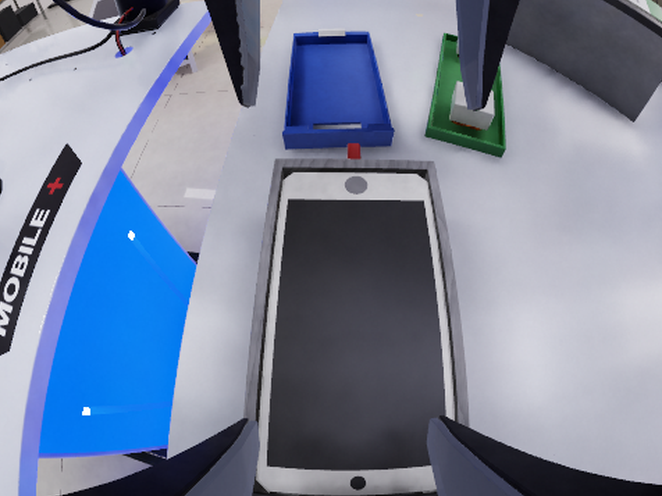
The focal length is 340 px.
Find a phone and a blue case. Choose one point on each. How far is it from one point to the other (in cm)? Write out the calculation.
Phone: at (355, 234), depth ≈ 12.0 cm
Blue case: at (335, 93), depth ≈ 22.7 cm
Offset across the image ≈ 8.6 cm
Depth offset = 22.7 − 12.0 = 10.7 cm
Straight-line distance = √(offset across the image² + depth offset²) = √(8.6² + 10.7²) = 13.7 cm
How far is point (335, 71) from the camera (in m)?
0.242
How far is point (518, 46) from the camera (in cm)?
27.1
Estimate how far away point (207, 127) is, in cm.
126.2
